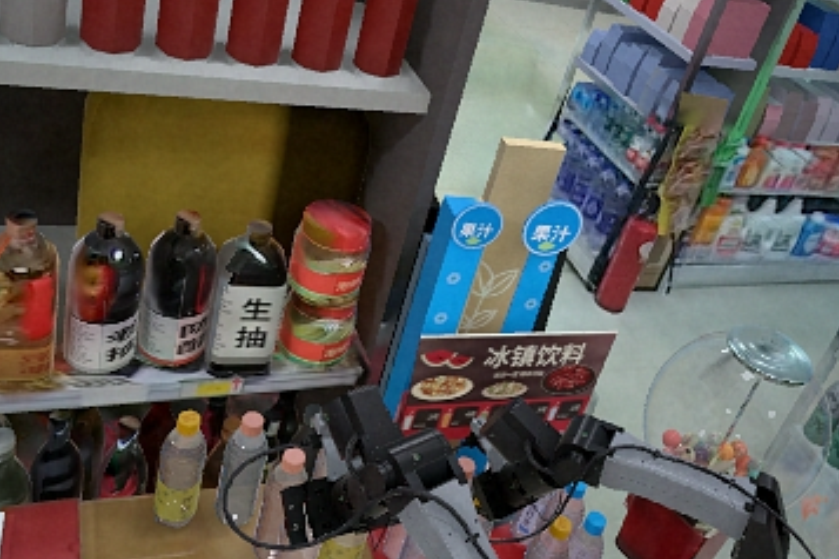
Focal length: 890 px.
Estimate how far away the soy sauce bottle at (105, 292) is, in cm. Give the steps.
Real span ≈ 9.5 cm
Opposite edges: (66, 288), (140, 296)
Apparent span = √((140 - 66)² + (296 - 288)²) = 74 px
Depth = focal length × real span / apparent span = 890 × 9.5 / 74 = 114.3 cm
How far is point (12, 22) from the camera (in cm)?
102.0
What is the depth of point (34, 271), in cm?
111.4
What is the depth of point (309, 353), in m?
1.343
